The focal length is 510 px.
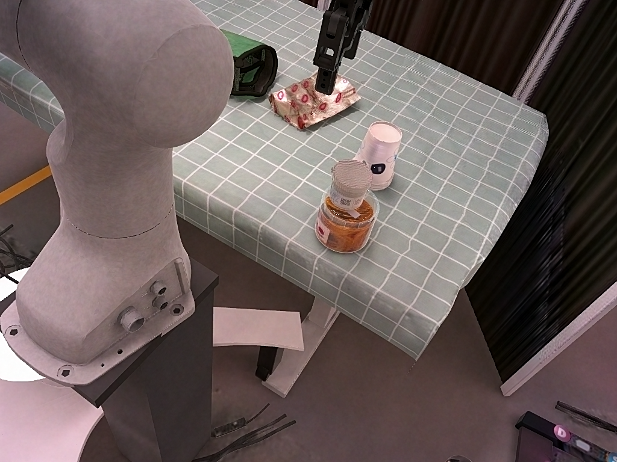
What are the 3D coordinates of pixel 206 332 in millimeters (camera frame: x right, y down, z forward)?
(-155, 154, 768)

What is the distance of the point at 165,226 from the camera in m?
0.53

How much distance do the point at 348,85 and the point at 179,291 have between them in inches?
21.02

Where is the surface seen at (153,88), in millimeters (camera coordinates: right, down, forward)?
(-97, -89, 316)

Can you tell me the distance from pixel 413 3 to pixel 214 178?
0.75 m

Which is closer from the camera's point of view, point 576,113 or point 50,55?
point 50,55

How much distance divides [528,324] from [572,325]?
16.8cm

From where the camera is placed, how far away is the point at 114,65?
0.31 meters

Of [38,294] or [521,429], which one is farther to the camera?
[521,429]

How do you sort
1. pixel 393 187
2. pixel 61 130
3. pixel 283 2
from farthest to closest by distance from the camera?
pixel 283 2 → pixel 393 187 → pixel 61 130

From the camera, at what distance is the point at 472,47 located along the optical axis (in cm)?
123.8

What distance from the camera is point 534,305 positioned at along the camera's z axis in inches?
49.03

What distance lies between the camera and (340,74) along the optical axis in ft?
3.36

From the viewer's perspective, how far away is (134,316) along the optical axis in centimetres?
53.5

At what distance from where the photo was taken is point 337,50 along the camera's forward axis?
0.53 metres

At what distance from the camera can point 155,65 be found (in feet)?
1.02

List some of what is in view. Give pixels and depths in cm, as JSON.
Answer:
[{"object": "clear jar", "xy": [337, 243], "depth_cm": 71.0}, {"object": "small jar", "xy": [354, 198], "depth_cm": 67.3}]

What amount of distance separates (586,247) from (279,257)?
0.71m
